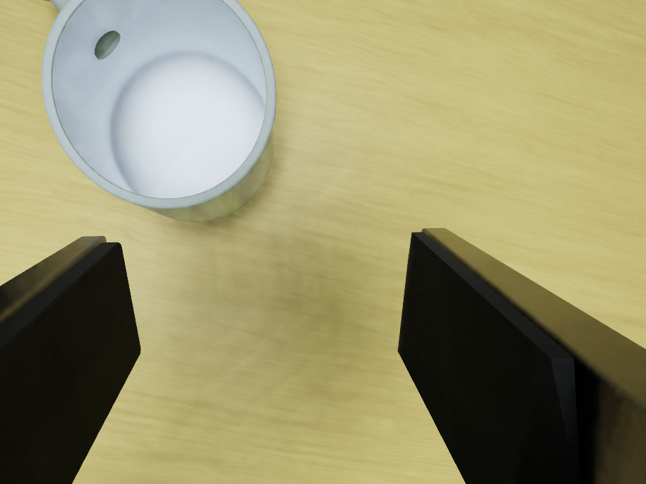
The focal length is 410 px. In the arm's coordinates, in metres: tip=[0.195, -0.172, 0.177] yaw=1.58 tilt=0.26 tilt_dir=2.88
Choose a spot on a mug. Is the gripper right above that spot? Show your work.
Mug: pixel (189, 98)
Where the gripper would land: (251, 243)
Offset right in the picture ~ -0.030 m
Offset up in the picture ~ 0.078 m
Picture right, in the arm's axes = (cos(yaw), sin(yaw)) = (cos(1.58), sin(1.58)) = (-0.009, 1.000)
Picture up, in the arm's axes = (-sin(yaw), cos(yaw)) = (-1.000, -0.009)
Move = offset right * picture right + offset up * picture up = -0.030 * (-0.009, 1.000) + 0.078 * (-1.000, -0.009) = (-0.078, -0.031) m
Target = tip + move = (0.195, -0.172) + (-0.078, -0.031) = (0.117, -0.203) m
Length of the move = sqrt((-0.078)**2 + (-0.031)**2) = 0.084 m
Lined up (within 0.02 m)? 0.084 >= 0.02, so no
